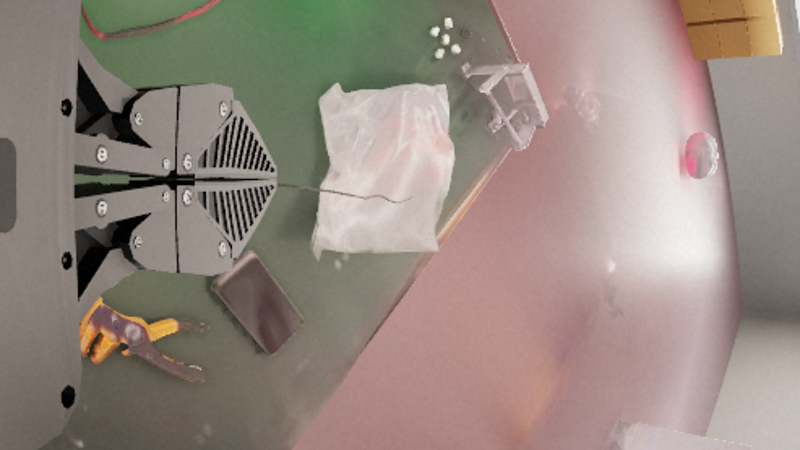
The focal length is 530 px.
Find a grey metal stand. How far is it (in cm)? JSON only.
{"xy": [526, 124], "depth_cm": 97.9}
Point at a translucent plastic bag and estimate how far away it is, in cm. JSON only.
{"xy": [412, 160], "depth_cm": 79.0}
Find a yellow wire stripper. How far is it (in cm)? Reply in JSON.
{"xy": [99, 315], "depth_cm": 48.5}
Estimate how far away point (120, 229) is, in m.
0.109
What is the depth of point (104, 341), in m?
0.489
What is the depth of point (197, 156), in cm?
14.0
